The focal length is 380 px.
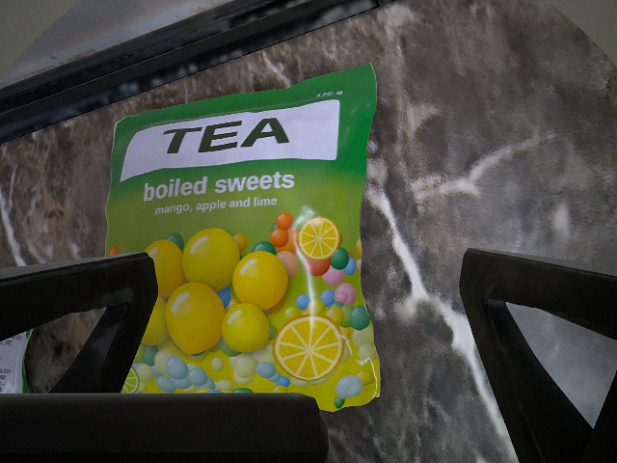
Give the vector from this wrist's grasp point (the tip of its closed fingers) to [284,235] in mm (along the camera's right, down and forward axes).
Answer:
(-8, -9, 34)

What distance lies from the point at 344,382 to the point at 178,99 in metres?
0.16

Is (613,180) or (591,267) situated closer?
(591,267)

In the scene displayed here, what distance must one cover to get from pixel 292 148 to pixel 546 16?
0.459 feet

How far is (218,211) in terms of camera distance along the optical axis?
0.15 metres

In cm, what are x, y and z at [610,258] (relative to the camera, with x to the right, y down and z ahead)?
(13.3, 1.2, 16.9)

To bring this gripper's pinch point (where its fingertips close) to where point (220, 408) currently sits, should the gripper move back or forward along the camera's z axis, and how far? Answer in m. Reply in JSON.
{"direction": "back", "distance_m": 0.087}

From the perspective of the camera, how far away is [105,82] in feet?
0.86

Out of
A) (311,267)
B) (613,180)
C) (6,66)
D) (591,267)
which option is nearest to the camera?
(6,66)

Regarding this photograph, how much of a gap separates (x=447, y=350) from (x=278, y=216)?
9.9 centimetres

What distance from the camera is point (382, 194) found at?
7.27 inches

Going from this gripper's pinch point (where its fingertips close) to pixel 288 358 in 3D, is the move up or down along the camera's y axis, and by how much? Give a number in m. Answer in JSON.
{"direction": "down", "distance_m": 0.040}

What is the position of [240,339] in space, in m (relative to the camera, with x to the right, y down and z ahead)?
(-0.027, 0.042, 0.151)

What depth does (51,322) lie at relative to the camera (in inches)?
7.92

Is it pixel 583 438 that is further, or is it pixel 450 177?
pixel 450 177

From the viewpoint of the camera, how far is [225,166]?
0.520ft

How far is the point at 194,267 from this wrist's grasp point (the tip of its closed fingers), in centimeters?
5.8

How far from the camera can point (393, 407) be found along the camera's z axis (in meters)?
0.17

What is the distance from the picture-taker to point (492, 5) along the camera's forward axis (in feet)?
0.61

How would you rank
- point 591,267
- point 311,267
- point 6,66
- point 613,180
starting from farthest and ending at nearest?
1. point 613,180
2. point 311,267
3. point 591,267
4. point 6,66

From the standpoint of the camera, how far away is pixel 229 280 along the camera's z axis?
150 mm

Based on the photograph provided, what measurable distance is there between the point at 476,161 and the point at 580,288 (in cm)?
12.8

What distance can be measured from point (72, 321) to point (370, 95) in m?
0.19

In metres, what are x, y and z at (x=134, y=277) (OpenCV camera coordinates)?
(-0.046, 0.012, 0.102)

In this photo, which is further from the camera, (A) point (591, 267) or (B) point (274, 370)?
(B) point (274, 370)

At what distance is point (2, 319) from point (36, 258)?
6.98 inches

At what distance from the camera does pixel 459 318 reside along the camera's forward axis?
0.17 meters
